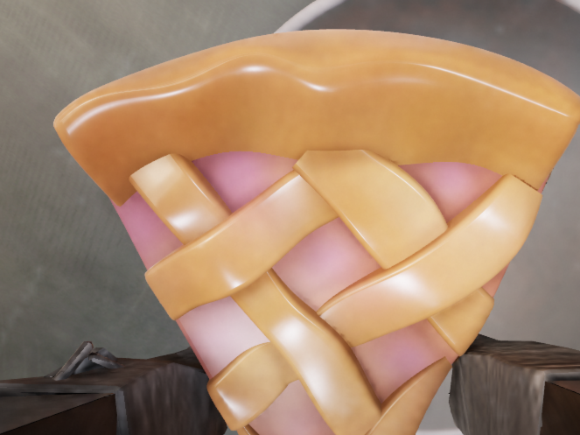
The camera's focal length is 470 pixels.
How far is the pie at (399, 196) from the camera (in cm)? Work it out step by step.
True span ≈ 5.2 cm
Endpoints: (178, 326), (577, 93)
Span in the image = √((577 − 178)² + (326 − 93)²) = 462 px
Distance from the camera = focal length × true span / span in the image = 470 × 5.2 / 462 = 5.3 cm
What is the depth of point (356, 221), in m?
0.053
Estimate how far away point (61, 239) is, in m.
0.236
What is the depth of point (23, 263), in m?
0.240
